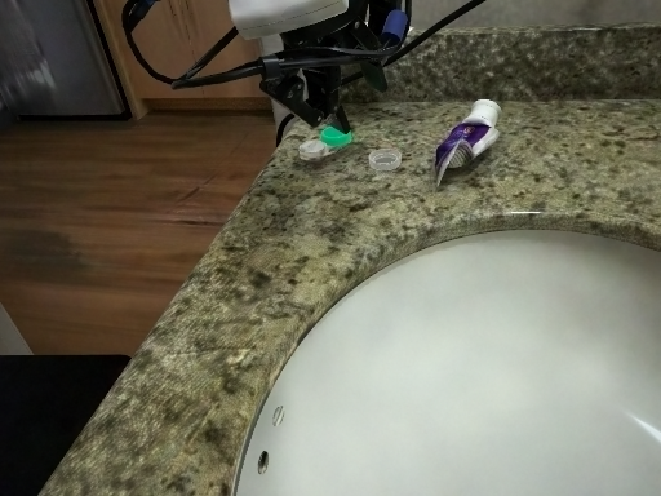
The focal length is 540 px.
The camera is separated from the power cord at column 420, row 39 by 51.8 centimetres.
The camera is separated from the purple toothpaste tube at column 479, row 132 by 50.9 centimetres.
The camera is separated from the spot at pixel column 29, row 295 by 184.5 centimetres.
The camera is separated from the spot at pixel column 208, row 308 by 38.4 centimetres.
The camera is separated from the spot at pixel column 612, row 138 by 51.5 centimetres.
